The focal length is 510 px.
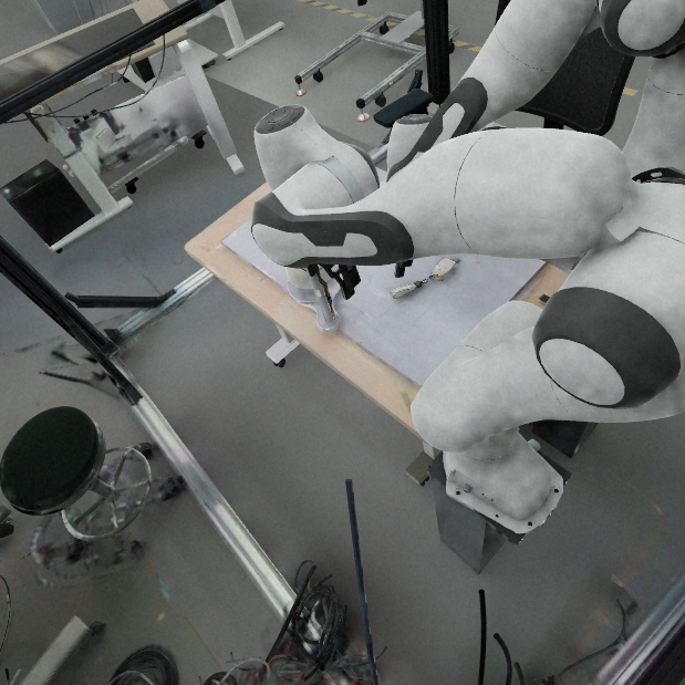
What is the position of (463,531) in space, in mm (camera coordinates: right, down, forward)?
(288, 450, 1206)

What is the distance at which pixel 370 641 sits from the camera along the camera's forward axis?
0.61 metres

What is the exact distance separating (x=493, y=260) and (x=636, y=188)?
0.90 meters

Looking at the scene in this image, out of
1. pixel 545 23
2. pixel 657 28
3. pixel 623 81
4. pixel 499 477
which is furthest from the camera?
pixel 623 81

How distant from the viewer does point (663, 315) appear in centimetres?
34.3

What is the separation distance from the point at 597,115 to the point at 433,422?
1.40m

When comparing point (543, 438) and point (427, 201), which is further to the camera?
point (543, 438)

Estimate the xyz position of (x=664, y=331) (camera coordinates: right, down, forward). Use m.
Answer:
(0.216, -0.007, 0.339)

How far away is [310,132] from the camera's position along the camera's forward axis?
2.063 feet

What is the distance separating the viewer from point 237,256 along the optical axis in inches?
58.75

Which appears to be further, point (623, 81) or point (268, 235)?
point (623, 81)

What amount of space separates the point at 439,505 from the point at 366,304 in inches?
20.17

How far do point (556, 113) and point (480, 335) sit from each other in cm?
137.6

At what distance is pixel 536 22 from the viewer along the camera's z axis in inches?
25.84

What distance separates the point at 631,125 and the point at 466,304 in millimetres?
1833

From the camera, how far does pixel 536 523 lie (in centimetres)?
89.6

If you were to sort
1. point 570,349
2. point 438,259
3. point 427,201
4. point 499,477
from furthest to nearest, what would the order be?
1. point 438,259
2. point 499,477
3. point 427,201
4. point 570,349

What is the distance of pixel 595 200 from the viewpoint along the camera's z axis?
36.4 centimetres

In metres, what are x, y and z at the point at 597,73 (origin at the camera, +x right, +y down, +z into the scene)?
(0.760, -0.803, 1.508)

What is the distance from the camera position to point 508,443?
814 millimetres

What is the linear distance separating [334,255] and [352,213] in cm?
6.4

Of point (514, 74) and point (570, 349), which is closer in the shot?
point (570, 349)

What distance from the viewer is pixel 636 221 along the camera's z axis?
1.243 feet
